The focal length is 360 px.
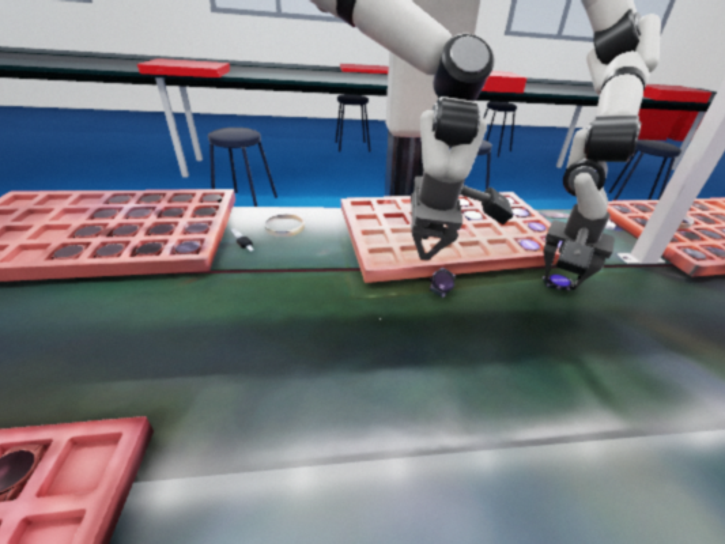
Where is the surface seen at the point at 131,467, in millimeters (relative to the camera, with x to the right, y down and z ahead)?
(-218, 186, 364)

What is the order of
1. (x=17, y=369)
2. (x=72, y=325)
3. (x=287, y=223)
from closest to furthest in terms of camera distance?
(x=17, y=369) → (x=72, y=325) → (x=287, y=223)

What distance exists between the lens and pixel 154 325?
553 millimetres

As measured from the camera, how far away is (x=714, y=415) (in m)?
0.430

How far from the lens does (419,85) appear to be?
77.5 centimetres

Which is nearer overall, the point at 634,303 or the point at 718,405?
the point at 718,405

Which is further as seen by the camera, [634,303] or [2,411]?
[634,303]

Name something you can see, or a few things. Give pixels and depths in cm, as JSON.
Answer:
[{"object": "post", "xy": [710, 136], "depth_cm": 55.7}]

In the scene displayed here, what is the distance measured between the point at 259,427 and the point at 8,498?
0.677 ft

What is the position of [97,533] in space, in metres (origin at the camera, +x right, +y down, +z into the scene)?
(-0.213, 0.213, 0.312)

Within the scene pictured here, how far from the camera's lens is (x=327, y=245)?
2.397 feet

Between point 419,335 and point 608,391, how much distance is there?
0.264 m

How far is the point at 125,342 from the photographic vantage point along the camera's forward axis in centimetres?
52.6

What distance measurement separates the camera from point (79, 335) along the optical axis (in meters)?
0.536

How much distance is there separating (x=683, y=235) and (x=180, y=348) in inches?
39.86

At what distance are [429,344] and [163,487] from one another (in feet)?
1.133

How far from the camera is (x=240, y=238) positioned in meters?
0.724

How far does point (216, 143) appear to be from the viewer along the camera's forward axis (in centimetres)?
219.5
